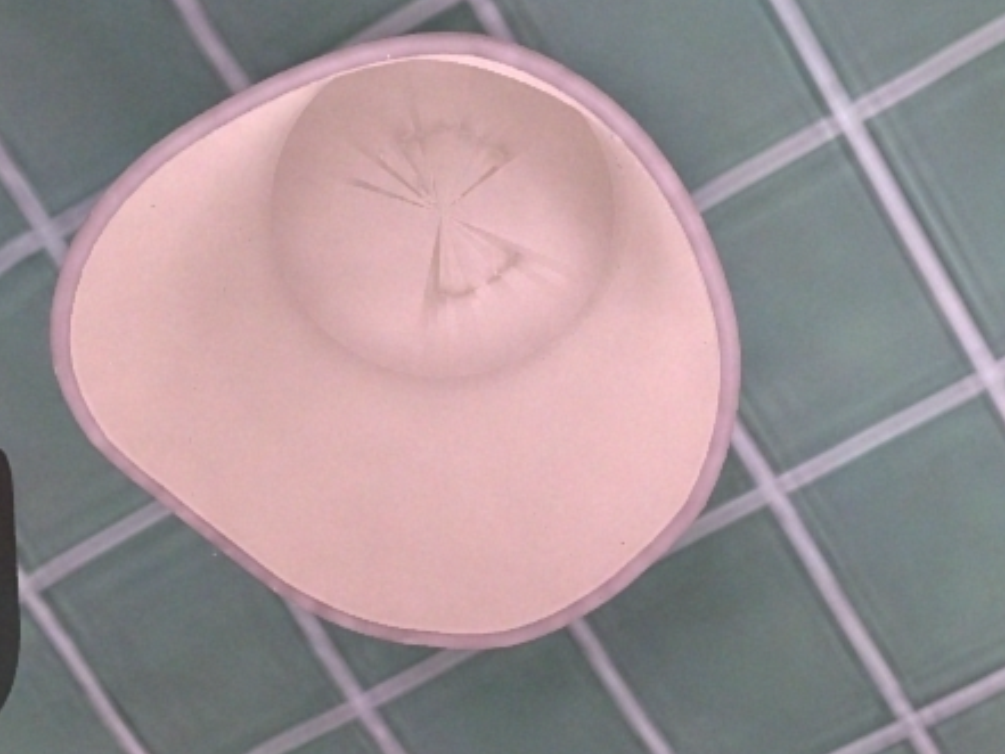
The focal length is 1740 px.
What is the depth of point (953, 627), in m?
0.28
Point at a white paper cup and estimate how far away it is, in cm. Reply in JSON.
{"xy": [479, 413], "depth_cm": 25.4}
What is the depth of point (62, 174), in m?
0.27
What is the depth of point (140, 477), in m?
0.20
